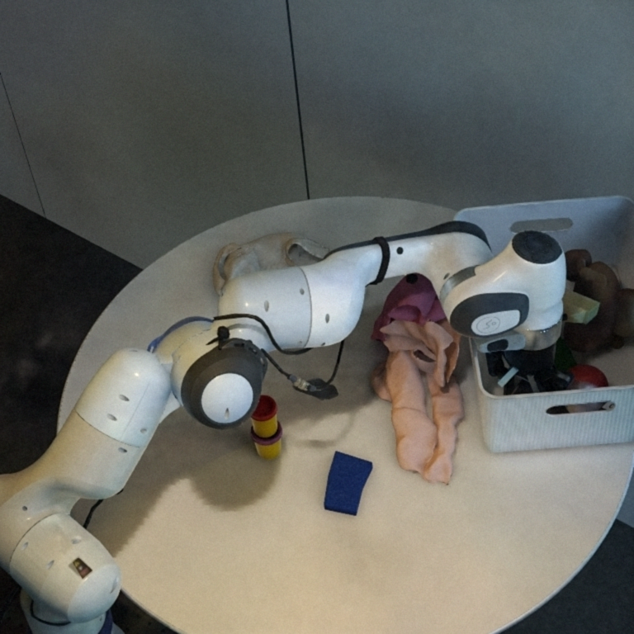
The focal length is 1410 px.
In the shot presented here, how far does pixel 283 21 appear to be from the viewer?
280.7 cm

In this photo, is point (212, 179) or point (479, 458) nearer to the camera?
point (479, 458)

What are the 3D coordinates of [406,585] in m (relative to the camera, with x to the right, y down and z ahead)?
(0.129, 0.386, 2.032)

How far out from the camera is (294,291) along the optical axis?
73.14 inches

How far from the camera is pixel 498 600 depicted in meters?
2.007

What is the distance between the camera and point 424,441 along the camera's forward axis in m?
2.169

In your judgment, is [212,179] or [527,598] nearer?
[527,598]

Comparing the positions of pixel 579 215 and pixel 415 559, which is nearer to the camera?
pixel 415 559

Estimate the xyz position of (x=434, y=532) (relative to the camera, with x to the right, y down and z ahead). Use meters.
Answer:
(0.173, 0.318, 2.084)

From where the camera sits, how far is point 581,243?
7.690 ft

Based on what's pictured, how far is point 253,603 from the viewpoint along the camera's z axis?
2029 millimetres

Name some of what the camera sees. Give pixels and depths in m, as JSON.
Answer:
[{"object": "peach towel", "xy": [402, 379], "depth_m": 2.209}, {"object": "clay tub", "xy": [265, 447], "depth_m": 2.155}, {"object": "blue sponge", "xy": [346, 496], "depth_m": 2.115}]

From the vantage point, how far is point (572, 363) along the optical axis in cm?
223.3

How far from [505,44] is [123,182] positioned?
1.441 meters

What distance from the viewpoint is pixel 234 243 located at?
2424mm

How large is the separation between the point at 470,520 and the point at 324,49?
1102mm

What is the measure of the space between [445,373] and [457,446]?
0.388 ft

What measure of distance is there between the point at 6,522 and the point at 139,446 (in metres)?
0.206
